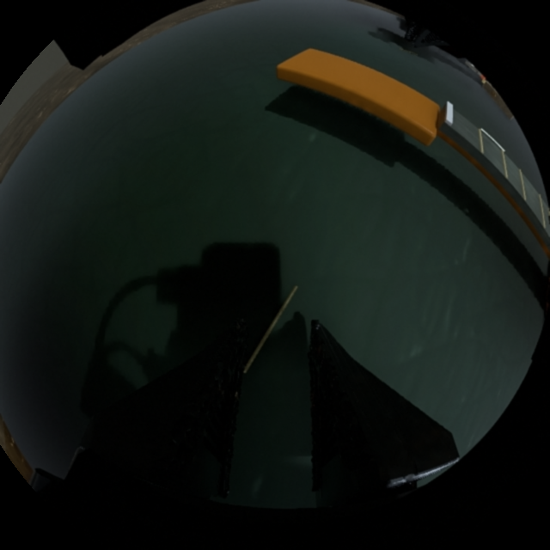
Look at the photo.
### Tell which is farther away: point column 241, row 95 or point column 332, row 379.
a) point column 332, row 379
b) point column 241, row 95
b

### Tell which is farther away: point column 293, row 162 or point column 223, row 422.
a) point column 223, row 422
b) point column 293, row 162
b

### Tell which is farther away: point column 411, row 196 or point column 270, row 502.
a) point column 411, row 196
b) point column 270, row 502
a

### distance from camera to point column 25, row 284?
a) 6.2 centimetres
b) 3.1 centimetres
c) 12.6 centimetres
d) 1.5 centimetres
c

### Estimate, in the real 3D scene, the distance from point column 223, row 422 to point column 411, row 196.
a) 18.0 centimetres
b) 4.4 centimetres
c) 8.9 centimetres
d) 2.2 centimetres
a

